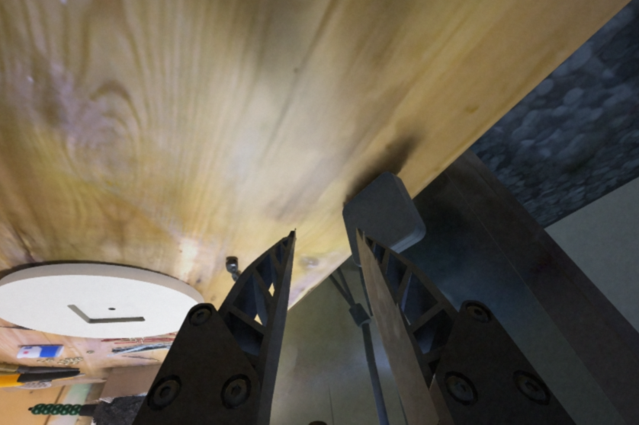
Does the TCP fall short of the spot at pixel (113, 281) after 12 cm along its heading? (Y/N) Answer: N
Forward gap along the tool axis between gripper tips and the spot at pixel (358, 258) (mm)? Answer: 32 mm
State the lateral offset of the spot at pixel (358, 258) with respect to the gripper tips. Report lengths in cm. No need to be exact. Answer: 3 cm to the right
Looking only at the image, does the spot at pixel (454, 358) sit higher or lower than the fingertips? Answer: lower
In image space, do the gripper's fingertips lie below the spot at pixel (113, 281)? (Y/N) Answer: N
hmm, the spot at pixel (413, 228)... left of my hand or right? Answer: right
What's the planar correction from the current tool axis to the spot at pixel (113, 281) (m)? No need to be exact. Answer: 0.20 m to the left, 0.12 m down
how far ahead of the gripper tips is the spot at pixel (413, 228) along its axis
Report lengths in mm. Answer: 20 mm
